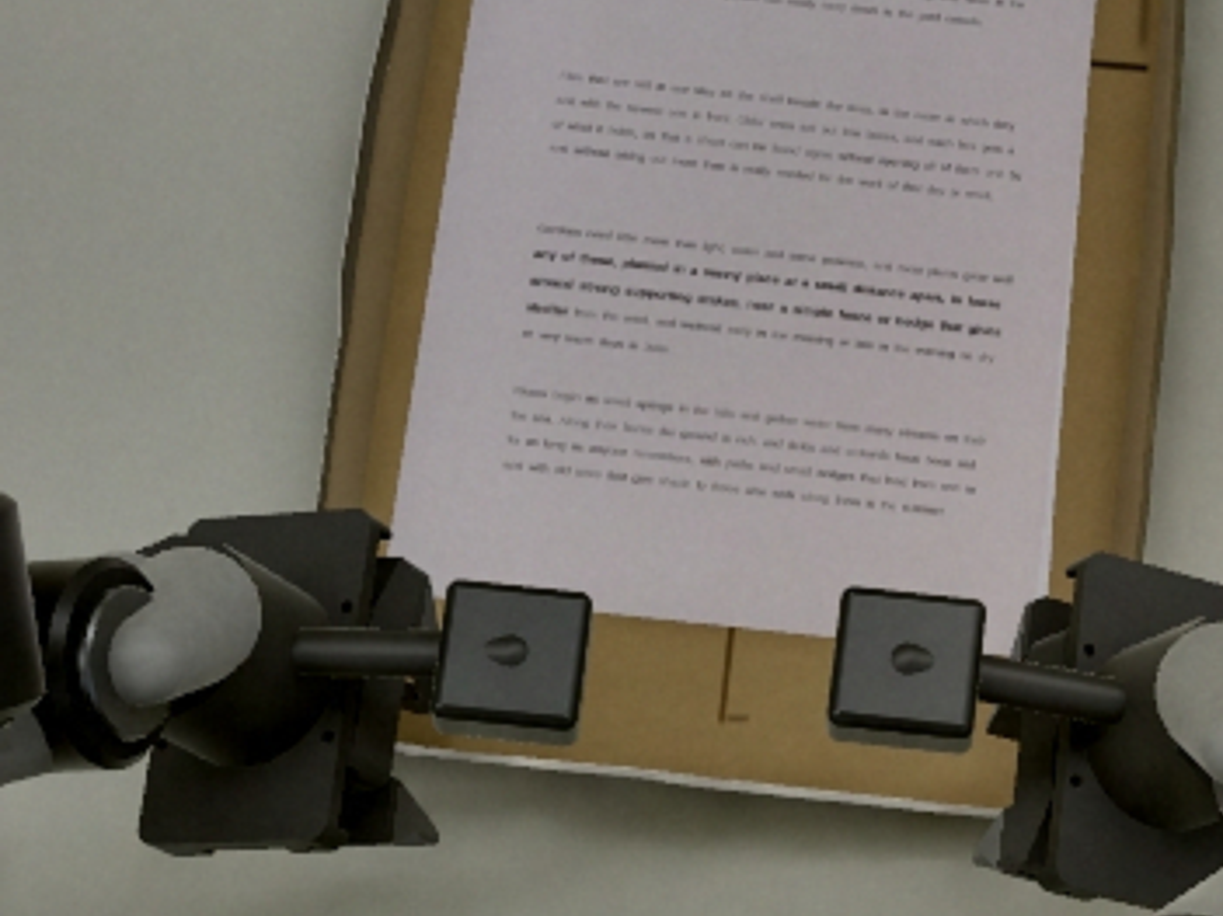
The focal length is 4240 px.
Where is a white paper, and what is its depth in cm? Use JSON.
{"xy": [625, 381], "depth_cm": 139.6}
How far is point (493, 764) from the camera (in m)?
1.361
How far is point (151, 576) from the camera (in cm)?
117.5
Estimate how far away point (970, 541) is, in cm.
138.6
